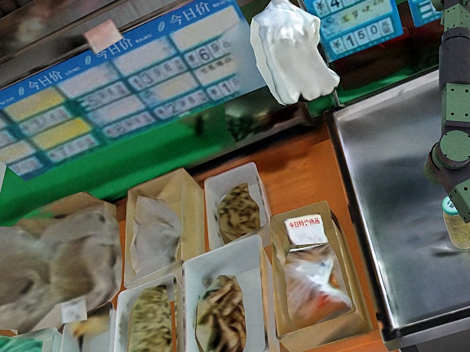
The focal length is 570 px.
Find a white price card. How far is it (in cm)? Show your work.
Position in the image: (297, 233)
Edges: (286, 233), (323, 227)
Apparent span = sqrt((323 - 286)^2 + (233 - 227)^2) = 37 px
Actual span ≈ 10.5 cm
Depth = focal length * actual span / apparent span = 570 * 10.5 / 37 = 161.8 cm
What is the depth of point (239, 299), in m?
1.651
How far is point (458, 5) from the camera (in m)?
1.034
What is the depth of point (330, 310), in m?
1.404
